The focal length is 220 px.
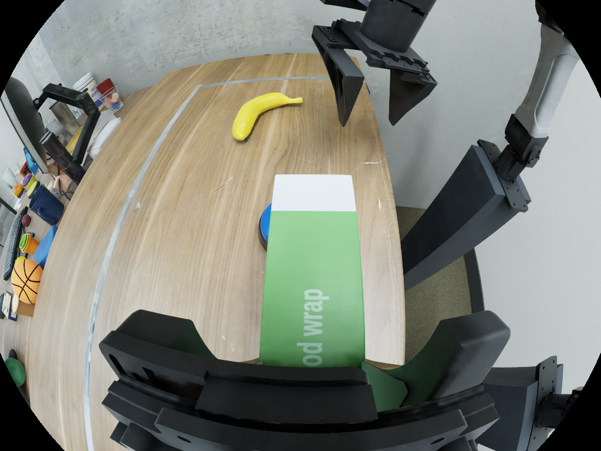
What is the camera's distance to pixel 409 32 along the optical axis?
0.14 m

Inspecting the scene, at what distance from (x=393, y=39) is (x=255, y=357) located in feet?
1.19

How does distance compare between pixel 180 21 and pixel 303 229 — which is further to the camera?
pixel 180 21

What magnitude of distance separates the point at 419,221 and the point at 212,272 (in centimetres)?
66.6

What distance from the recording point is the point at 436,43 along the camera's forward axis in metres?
0.48

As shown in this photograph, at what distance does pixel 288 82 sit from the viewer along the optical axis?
0.50 meters

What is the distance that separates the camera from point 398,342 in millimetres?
222

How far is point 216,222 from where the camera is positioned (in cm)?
30.5

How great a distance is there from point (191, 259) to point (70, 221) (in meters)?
0.39

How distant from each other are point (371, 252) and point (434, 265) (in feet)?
1.88

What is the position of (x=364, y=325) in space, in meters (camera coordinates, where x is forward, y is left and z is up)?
(0.113, -0.035, -0.056)

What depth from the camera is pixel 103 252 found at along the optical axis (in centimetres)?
28.5

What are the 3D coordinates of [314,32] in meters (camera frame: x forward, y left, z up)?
(0.188, -0.016, 0.218)

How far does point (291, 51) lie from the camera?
0.62m

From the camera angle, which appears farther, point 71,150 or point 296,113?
point 71,150

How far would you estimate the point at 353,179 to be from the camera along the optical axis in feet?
1.10

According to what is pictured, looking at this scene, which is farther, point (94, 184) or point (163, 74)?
point (163, 74)
